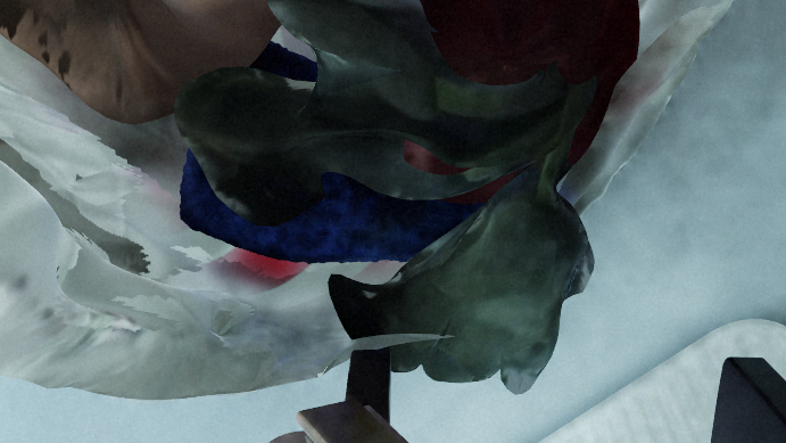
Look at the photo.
<question>Must the end effector translate rightward to align with the spot at pixel <109, 123>? Answer yes or no.</question>
<answer>No.</answer>
<question>What left-right and up-down translation of the end effector aligns it with the red green artificial plant near <511, 96>, leaving depth alone (mm)? Use a full sentence.</question>
<answer>Lining up the fingers on the red green artificial plant near <511, 96> means moving them 2 millimeters left and 48 millimeters up.</answer>
<question>In the camera on the hand, the spot at pixel <109, 123> is how much up or down from the gripper center line (mm)? Use a full sentence.</question>
<answer>To bring the jaws onto the spot at pixel <109, 123> vertically in the wrist view, the gripper should travel 26 millimeters up.</answer>
<question>By how much should the gripper move forward to bring its tips level with the red green artificial plant near <511, 96> (mm)? Use a full sentence.</question>
<answer>Along where the gripper points, the separation between its tips and the red green artificial plant near <511, 96> is 59 millimeters.</answer>
